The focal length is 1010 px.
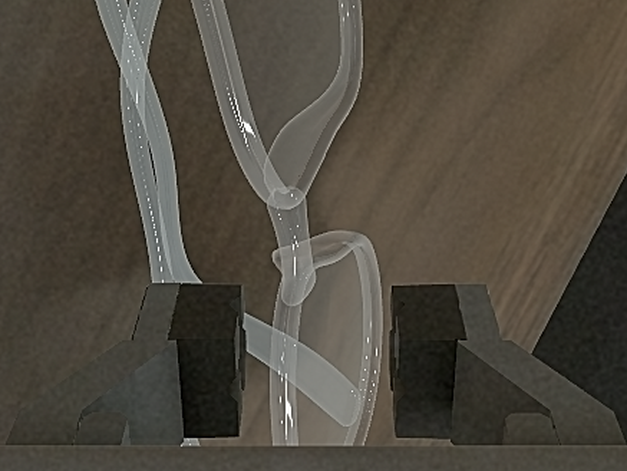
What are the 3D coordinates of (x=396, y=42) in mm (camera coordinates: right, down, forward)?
(16, -37, 189)

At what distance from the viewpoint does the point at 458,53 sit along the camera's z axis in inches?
7.83

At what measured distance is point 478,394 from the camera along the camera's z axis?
140mm

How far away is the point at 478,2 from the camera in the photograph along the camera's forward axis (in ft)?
0.642

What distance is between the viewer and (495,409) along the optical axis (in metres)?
0.137

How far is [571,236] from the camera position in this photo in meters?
0.244

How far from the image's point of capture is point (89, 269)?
0.175m

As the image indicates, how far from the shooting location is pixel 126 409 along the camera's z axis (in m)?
0.135

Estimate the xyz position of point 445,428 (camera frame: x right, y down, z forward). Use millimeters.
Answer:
(19, 28, 149)

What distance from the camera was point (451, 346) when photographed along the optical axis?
14.2cm

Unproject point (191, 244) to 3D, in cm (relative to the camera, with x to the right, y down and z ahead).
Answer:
(-2.2, 0.2, 18.4)

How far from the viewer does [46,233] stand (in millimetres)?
168
